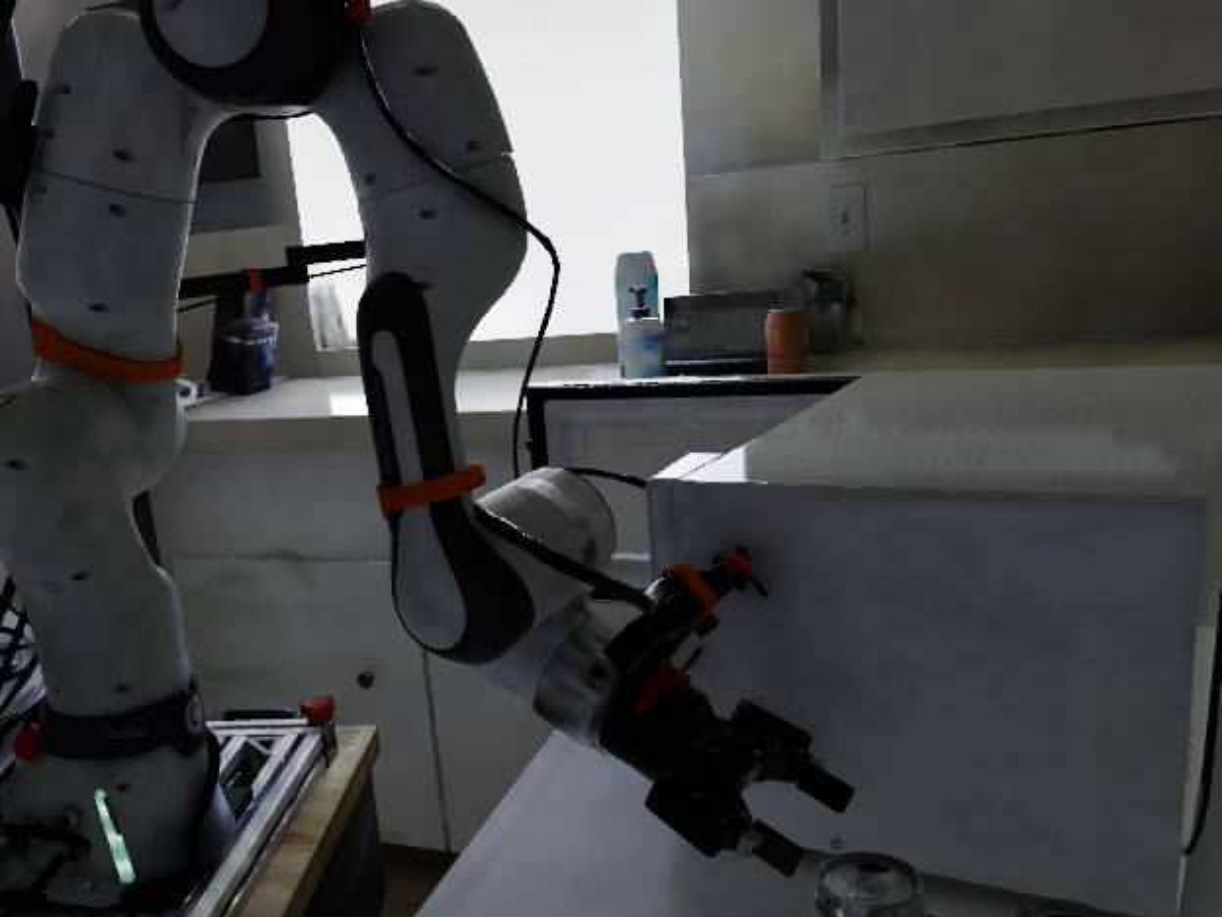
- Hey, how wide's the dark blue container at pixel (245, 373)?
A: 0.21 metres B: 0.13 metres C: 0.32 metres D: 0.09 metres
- B
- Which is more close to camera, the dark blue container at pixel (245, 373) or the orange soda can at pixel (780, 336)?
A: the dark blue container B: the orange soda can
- B
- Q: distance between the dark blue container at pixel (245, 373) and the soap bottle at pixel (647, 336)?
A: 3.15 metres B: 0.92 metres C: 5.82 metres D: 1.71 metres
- B
